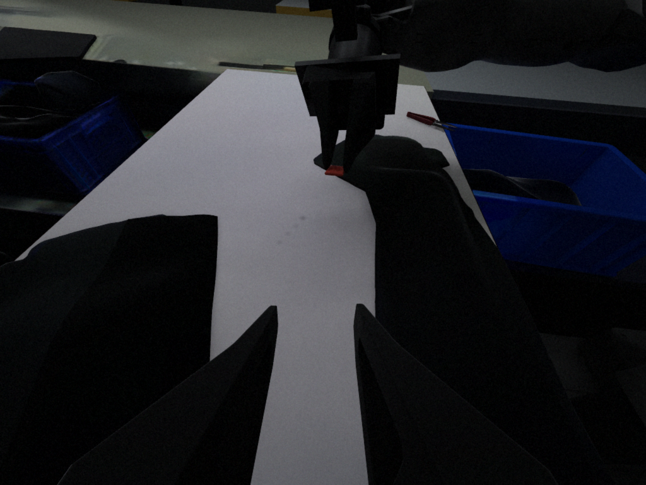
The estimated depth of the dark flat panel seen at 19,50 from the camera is 78.2 centimeters.
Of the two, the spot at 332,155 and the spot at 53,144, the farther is the spot at 53,144.
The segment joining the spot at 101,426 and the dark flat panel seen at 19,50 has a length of 124.3 centimeters.
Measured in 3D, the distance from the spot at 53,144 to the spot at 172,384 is 79.7 centimeters.
